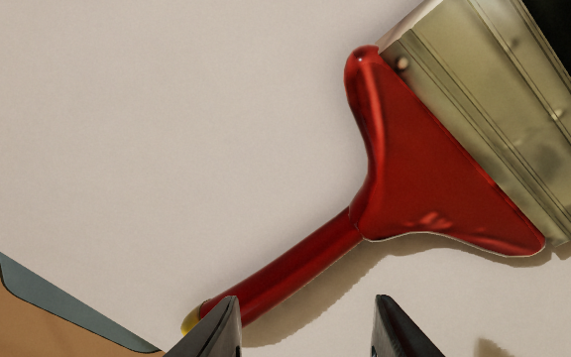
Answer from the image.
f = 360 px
Which of the two, the spot at pixel [417, 336] or the spot at pixel [282, 289], is further from the camera?
=> The spot at pixel [282, 289], it's more distant.
What's the camera depth reading for the spot at pixel [273, 19]?
=> 10.6 centimetres, roughly.
Is the spot at pixel [59, 264] farther from the camera than the spot at pixel [304, 46], or is it the other way around?
=> The spot at pixel [59, 264].
Which sits further from the lens, the spot at pixel [79, 275] or the spot at pixel [204, 134]?
=> It's the spot at pixel [79, 275].
